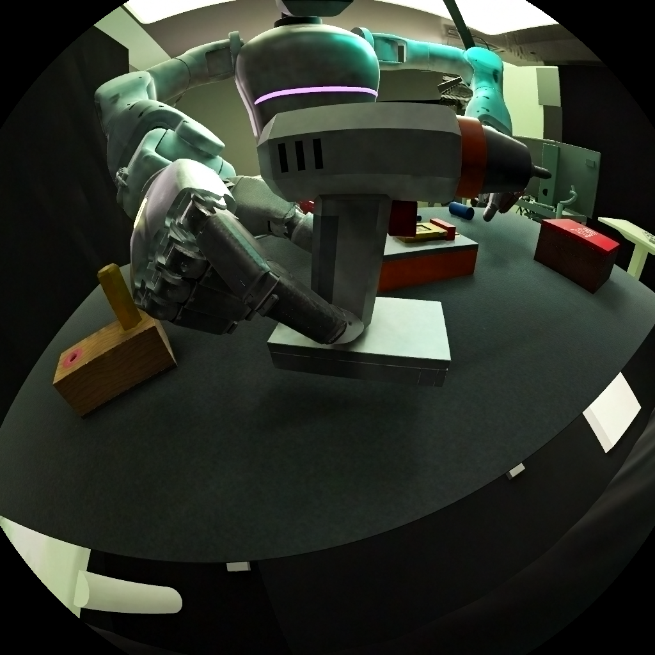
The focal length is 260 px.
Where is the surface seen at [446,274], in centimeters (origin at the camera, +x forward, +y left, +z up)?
(29.2, -14.3, 6.4)

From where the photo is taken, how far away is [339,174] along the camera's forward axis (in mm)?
86

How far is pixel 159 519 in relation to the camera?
4.14 inches

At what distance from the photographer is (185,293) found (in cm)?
12.1

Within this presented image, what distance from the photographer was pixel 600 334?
0.612ft

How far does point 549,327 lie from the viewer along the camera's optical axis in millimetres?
209

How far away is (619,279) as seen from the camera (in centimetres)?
28.5

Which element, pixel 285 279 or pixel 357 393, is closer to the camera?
pixel 285 279

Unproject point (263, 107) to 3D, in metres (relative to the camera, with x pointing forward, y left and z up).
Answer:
(0.398, 0.131, 0.452)

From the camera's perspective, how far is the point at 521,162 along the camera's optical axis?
0.225 ft

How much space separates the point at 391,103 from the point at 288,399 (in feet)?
0.588

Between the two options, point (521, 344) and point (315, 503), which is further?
point (521, 344)

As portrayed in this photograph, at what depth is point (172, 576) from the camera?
47.2 centimetres

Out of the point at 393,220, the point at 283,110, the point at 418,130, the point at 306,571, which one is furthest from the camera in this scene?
the point at 306,571

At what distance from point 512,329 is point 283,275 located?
230 mm

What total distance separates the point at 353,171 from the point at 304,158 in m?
0.019

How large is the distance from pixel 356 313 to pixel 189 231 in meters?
0.089

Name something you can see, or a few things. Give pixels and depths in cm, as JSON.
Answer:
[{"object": "case", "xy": [450, 263], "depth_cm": 28.5}, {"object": "tool block", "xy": [152, 356], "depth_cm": 19.2}, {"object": "box", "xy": [551, 256], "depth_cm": 30.4}, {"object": "drill", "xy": [428, 157], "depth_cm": 7.4}, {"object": "screwdriver", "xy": [126, 318], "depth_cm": 17.7}]
